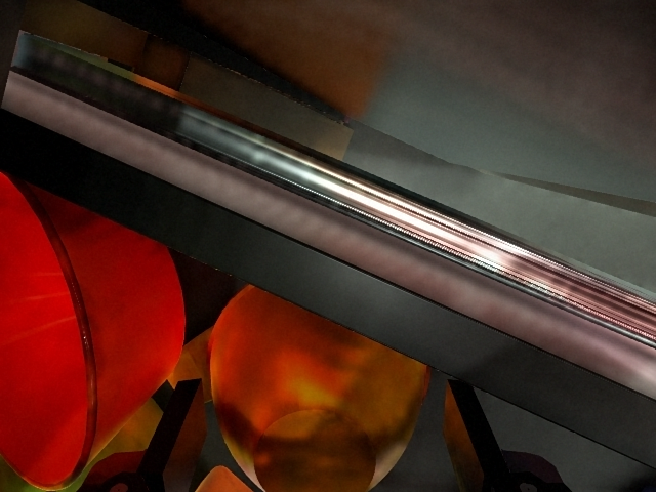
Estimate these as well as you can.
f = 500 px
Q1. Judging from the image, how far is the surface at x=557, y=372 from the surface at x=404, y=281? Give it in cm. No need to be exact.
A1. 3 cm

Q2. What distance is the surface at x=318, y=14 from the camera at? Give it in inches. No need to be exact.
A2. 3 in

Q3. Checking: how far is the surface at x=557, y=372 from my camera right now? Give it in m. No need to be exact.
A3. 0.10 m

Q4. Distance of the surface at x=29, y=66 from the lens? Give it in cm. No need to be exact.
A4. 15 cm

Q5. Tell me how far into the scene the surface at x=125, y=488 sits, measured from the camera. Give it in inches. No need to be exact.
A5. 4 in

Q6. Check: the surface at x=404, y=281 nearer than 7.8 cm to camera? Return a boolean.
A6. False

